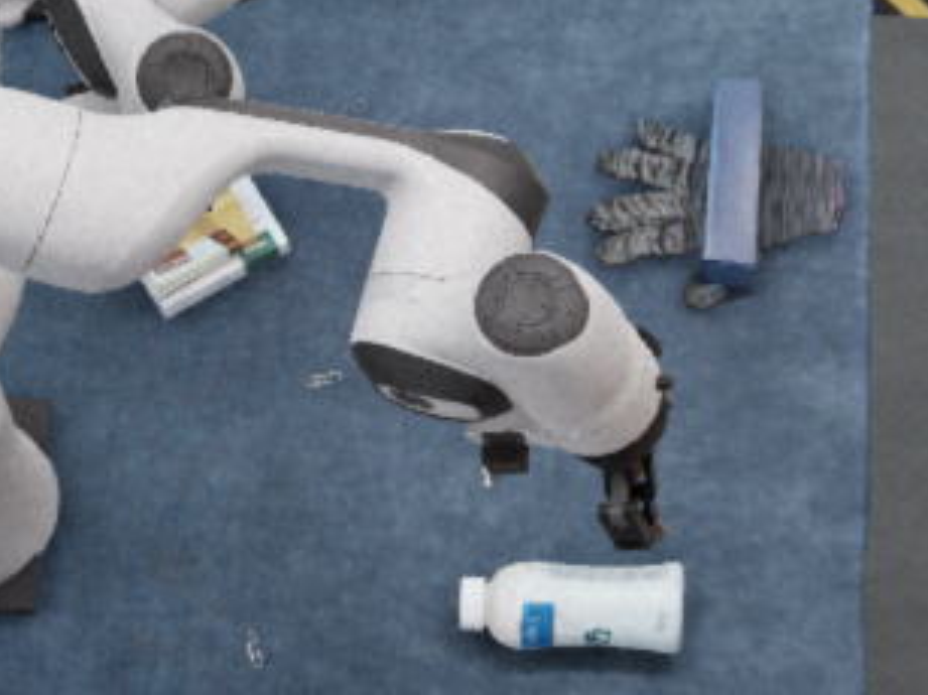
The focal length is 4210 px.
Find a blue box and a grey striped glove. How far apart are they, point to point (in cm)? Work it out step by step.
Blue box: pixel (739, 219), depth ≈ 337.4 cm
Grey striped glove: pixel (678, 182), depth ≈ 343.4 cm
Offset across the image ≈ 5.9 cm
Depth offset = 343.4 − 337.4 = 6.0 cm
Total distance = √(offset across the image² + depth offset²) = √(5.9² + 6.0²) = 8.4 cm
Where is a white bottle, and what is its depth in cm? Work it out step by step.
Pixel: (578, 602)
Edge pixels: (484, 607), (683, 607)
Size in pixels = 683 − 484 = 199 px
Physical size ≈ 15.3 cm
Distance = focal length × physical size ÷ size in pixels = 4210 × 15.3 ÷ 199 = 323.7 cm
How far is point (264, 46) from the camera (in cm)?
346.2
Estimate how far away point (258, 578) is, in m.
3.27
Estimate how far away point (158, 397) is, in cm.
332.8
